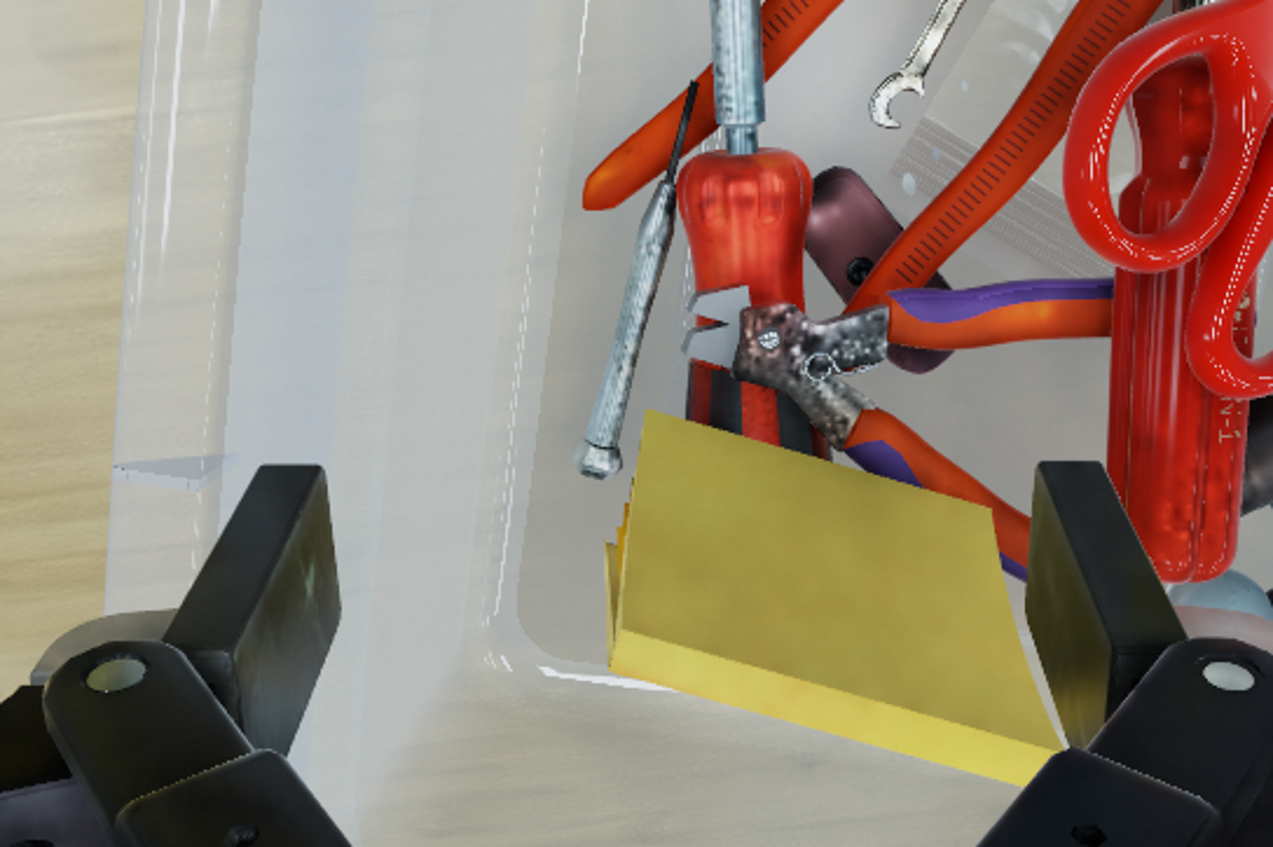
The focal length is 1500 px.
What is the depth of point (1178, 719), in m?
0.120
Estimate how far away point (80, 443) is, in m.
0.340
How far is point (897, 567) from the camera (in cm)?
28.5
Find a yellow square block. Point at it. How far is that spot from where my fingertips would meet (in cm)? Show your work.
Where the fingertips would meet: pixel (683, 496), depth ≈ 18.3 cm
Yellow square block: pixel (836, 618), depth ≈ 26.3 cm
Forward = object depth - fingertip depth = 26.3 - 18.3 = 8.0 cm
Right of the fingertips ≈ 2.6 cm
Down from the fingertips ≈ 3.0 cm
Total distance = √(forward² + right² + down²) = √(8.0² + 2.6² + 3.0²) = 8.9 cm
